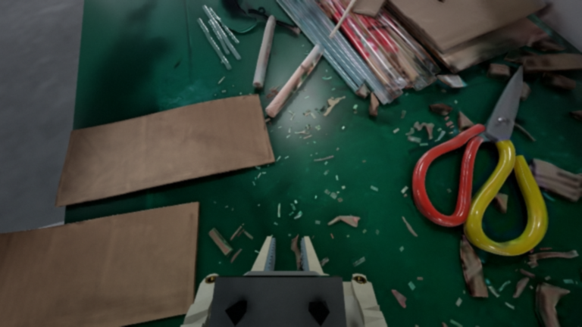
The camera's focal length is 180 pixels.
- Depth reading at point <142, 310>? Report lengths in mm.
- About 153 millimeters
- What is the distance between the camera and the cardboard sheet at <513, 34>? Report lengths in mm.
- About 246 millimeters
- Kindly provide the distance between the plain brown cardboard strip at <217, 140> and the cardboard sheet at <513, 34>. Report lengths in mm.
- About 417 millimeters
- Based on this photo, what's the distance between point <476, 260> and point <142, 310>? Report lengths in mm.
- About 295 millimeters
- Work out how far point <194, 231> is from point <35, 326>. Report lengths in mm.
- About 141 millimeters
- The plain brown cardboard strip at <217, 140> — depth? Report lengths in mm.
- About 202 millimeters
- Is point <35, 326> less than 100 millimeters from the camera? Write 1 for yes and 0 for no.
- 0
